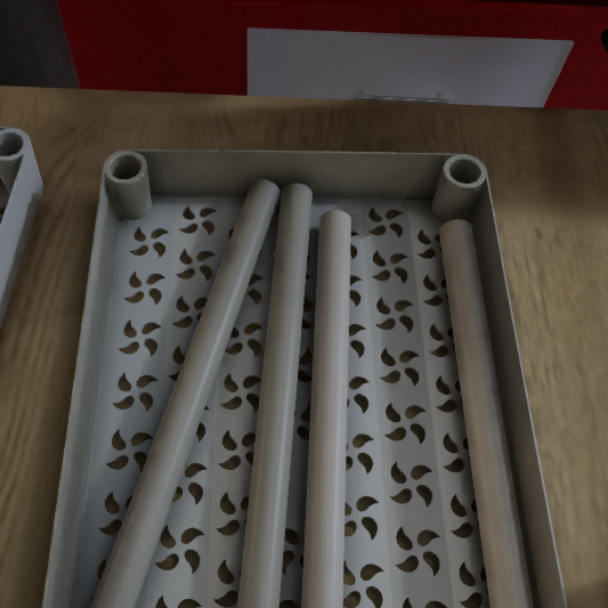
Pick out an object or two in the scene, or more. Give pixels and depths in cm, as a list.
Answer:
- white tube (116, 575): 28.0 cm

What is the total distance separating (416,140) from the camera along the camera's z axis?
43.5 centimetres

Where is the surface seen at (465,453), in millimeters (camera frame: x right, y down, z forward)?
(74, 69, 334)

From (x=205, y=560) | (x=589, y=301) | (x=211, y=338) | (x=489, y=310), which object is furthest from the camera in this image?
(x=589, y=301)

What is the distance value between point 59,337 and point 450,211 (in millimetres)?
214

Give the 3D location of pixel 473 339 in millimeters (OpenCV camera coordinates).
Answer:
(80, 17, 346)

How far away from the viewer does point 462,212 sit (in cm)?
39.2

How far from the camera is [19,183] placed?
0.359 metres

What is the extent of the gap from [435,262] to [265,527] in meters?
0.169

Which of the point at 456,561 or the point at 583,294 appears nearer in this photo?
the point at 456,561

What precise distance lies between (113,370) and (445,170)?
0.195 meters

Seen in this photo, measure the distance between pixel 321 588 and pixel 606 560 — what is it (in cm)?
12.9

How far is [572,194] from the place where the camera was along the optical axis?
0.421 m

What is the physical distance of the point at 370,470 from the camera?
0.331 meters

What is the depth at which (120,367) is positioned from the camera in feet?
1.125

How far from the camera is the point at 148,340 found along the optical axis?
357mm

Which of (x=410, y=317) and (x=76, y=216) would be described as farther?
(x=76, y=216)

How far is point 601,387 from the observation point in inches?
14.20
